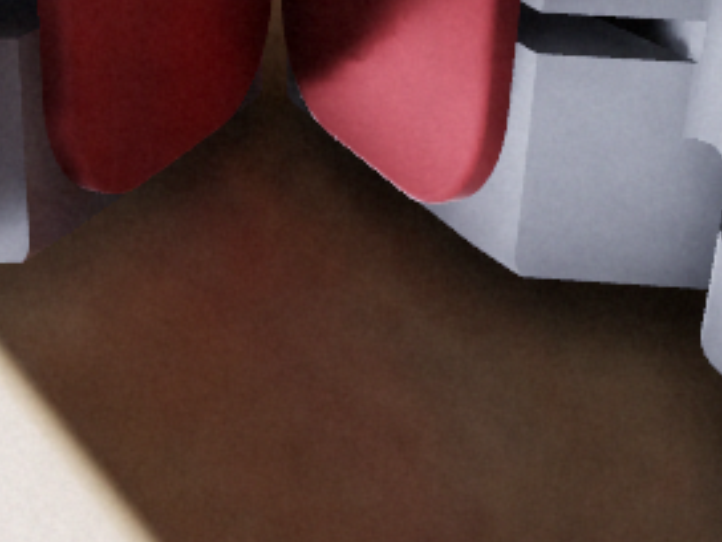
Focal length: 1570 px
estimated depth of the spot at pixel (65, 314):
11.3 cm.
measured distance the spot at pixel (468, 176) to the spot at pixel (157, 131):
2.3 cm.
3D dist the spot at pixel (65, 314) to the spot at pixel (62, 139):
1.6 cm.
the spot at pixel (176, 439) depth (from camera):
10.3 cm.
